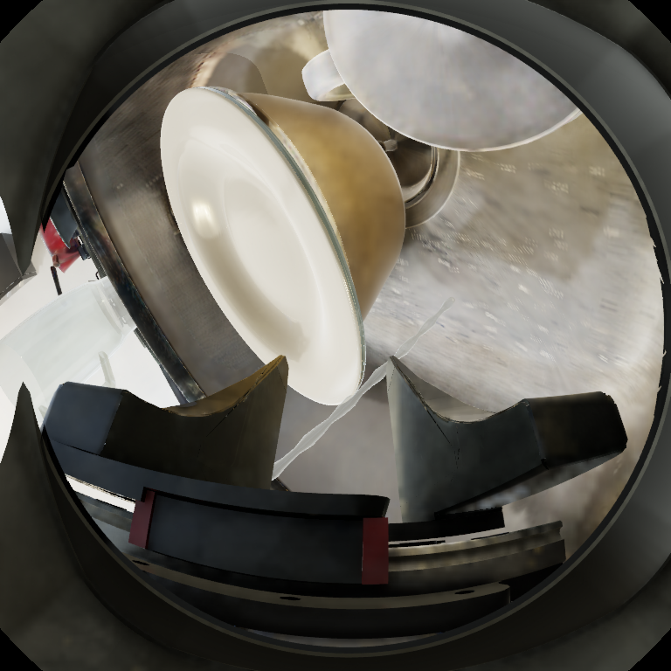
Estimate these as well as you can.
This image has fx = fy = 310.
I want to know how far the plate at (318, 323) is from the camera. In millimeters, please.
~179mm
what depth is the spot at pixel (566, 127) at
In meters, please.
~0.085m
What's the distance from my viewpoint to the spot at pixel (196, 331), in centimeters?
~32.2cm
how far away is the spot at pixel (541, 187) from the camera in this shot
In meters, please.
~0.113m
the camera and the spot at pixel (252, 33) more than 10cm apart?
yes
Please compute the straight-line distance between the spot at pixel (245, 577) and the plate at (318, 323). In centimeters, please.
~15.5cm
